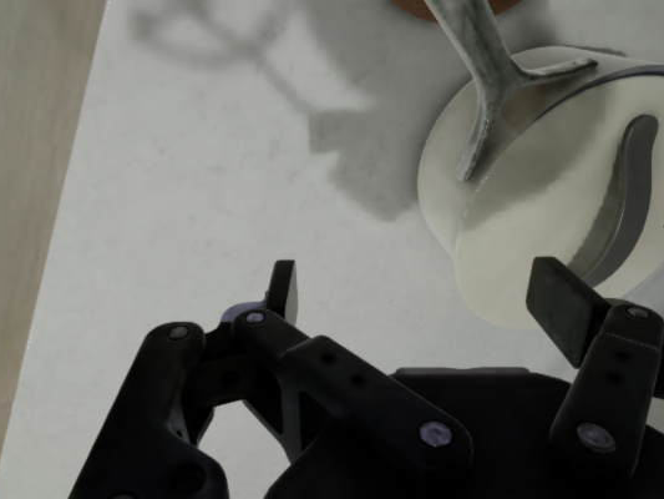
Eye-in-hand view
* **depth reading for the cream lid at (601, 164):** 278 millimeters.
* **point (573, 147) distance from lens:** 266 millimeters.
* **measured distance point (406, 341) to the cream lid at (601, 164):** 296 millimeters.
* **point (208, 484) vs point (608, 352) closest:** Point (208, 484).
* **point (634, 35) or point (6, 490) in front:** Point (634, 35).
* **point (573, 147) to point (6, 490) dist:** 683 millimeters.
